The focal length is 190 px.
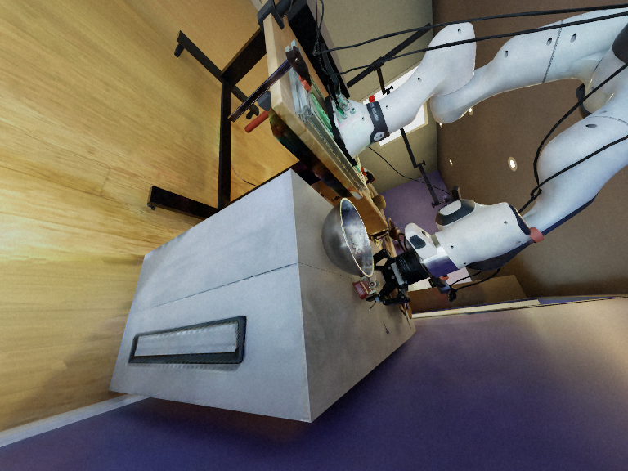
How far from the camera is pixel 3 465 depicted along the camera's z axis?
0.33 meters

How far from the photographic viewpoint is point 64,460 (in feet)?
1.03

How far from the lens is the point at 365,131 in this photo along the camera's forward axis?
636 millimetres

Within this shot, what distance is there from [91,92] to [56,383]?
3.466 ft

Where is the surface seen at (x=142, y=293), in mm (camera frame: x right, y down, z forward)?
(-604, 203, 678)

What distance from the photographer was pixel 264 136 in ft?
6.09

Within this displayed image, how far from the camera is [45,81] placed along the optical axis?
0.69 metres

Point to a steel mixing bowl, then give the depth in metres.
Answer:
(353, 248), 0.541 metres

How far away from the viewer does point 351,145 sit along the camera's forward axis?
0.66 meters

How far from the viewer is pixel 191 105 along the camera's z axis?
4.013 ft

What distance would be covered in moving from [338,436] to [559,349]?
0.63 m

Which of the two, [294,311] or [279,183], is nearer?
[294,311]

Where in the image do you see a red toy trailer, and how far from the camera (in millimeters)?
(361, 287), 519 millimeters

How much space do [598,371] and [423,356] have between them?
34.3cm

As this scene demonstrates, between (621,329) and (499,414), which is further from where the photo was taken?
(621,329)

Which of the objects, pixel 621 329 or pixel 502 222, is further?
pixel 621 329

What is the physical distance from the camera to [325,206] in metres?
0.54

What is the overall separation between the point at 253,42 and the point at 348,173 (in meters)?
1.20

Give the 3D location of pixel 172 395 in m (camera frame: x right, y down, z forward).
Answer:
(-0.315, 0.355, 0.427)
